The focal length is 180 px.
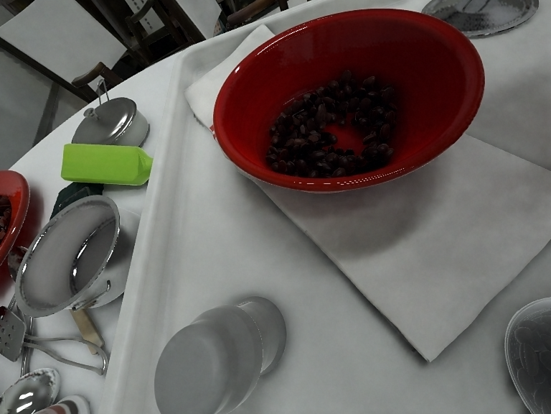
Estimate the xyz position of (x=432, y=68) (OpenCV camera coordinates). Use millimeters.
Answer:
(104, -92, 122)

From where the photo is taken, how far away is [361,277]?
11.6 cm

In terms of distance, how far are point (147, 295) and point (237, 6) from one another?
1.460 meters

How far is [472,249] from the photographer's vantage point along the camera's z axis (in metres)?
0.111

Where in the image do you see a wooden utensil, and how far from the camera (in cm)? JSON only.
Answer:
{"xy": [82, 322], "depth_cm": 15.9}

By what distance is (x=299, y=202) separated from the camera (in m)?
0.149

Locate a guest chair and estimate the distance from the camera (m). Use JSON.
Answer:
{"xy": [49, 35], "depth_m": 0.853}

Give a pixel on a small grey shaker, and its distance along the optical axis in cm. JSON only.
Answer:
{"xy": [206, 371], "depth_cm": 6.0}

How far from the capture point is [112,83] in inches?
29.27

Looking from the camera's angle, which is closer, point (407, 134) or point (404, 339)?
point (404, 339)

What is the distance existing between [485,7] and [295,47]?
0.693 feet

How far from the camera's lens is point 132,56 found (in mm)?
1115

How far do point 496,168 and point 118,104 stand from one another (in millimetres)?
397

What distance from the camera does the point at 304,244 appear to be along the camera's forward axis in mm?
140

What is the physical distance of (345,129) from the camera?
169mm

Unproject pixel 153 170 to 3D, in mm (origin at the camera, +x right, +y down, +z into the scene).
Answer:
(-118, -35, 177)

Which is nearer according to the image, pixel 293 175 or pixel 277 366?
pixel 277 366

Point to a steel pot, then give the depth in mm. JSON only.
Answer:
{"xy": [70, 245], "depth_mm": 186}

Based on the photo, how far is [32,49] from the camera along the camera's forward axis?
0.800 m

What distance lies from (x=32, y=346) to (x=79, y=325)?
4.6 centimetres

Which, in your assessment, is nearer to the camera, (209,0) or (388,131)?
(388,131)
